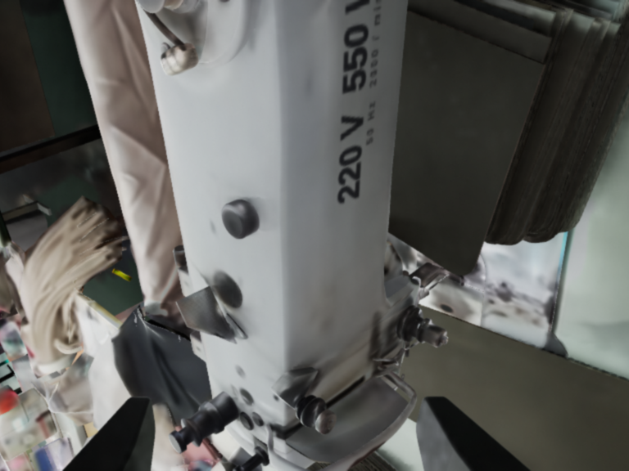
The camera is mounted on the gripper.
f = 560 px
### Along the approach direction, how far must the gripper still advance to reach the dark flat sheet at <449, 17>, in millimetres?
Only counting the approach direction, the dark flat sheet at <449, 17> is forward of the fingertip plane by 242 millimetres.

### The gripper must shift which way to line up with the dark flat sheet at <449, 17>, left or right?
Measured against the claw, the dark flat sheet at <449, 17> lies right.

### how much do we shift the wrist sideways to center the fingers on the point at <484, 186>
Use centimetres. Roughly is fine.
With respect to the gripper tips, the lateral displacement of the point at <484, 186> is 13 centimetres right.

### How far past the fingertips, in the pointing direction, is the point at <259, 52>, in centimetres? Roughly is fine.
Along where the gripper points, the separation between its tips and the point at <259, 52> is 15 centimetres.

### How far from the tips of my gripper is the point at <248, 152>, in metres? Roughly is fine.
From the end effector fingertips to the point at <248, 152> it is 0.15 metres.

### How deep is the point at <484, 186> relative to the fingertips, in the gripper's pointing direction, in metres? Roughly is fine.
Looking down the gripper's axis, the fingertips are behind the point at <484, 186> by 0.21 metres.

